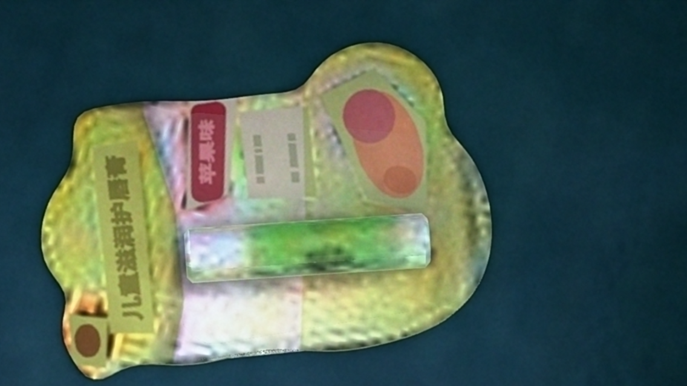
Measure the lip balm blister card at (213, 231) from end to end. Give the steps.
Physical span ≈ 13.0 cm
Edge pixels: (50, 271), (477, 168)
Span in pixels = √((477 - 50)² + (271 - 168)²) = 439 px
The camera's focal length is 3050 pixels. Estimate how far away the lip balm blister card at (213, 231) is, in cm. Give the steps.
Distance = focal length · physical span / span in pixels = 3050 · 13.0 / 439 = 90.3 cm
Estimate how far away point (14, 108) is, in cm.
90.9
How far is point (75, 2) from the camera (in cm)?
91.6
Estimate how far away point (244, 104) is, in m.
0.908
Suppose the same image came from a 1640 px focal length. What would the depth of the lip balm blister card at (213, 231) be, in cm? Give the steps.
Distance = focal length · physical span / span in pixels = 1640 · 13.0 / 439 = 48.6 cm
